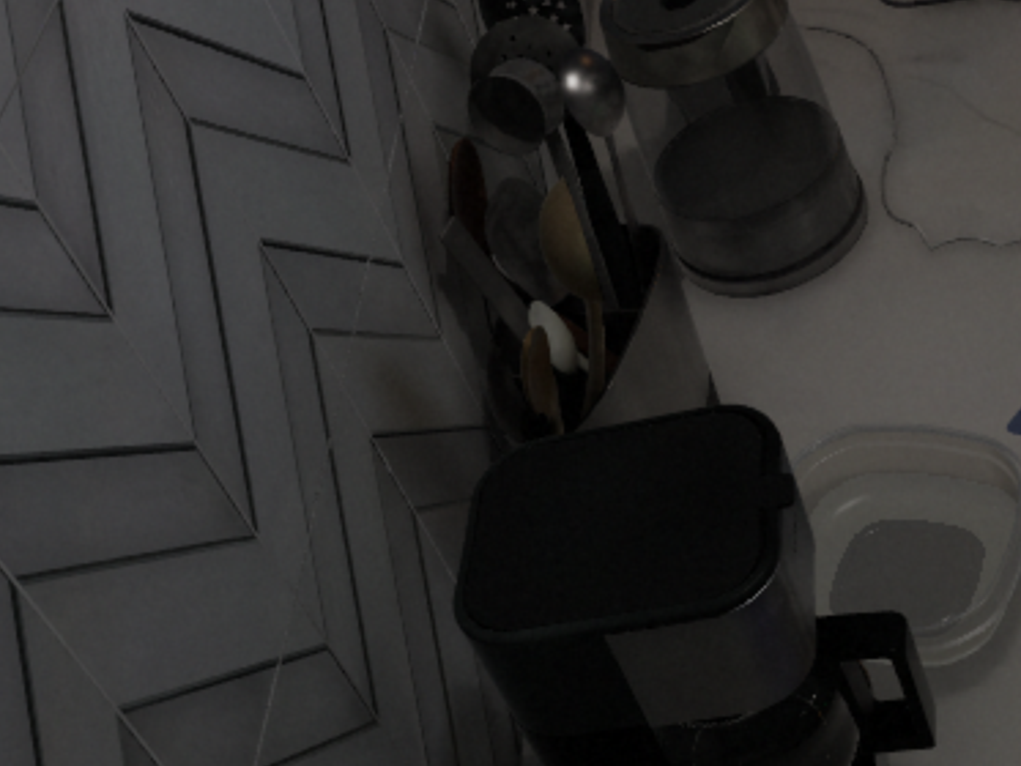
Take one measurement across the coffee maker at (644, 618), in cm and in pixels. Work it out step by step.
Actual span ≈ 17.6 cm
Endpoints: (473, 652), (815, 586)
Span in the image = √((815 - 473)² + (652 - 586)²) = 348 px
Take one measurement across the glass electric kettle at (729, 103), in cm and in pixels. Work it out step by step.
Actual span ≈ 14.2 cm
Endpoints: (635, 138), (818, 71)
Span in the image = √((818 - 635)² + (138 - 71)²) = 195 px
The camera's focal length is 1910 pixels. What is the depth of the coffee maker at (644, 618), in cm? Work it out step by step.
Distance from the camera = focal length × actual span / span in the image = 1910 × 17.6 / 348 = 96.6 cm
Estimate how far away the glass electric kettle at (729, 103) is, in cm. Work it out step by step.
Distance from the camera = focal length × actual span / span in the image = 1910 × 14.2 / 195 = 139.1 cm
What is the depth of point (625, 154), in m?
1.659
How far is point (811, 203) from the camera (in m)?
1.418
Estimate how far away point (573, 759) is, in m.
0.986
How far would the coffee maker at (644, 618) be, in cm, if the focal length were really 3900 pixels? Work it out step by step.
Distance from the camera = focal length × actual span / span in the image = 3900 × 17.6 / 348 = 197.2 cm
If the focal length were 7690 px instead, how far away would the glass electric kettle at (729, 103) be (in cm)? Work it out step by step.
Distance from the camera = focal length × actual span / span in the image = 7690 × 14.2 / 195 = 560.0 cm
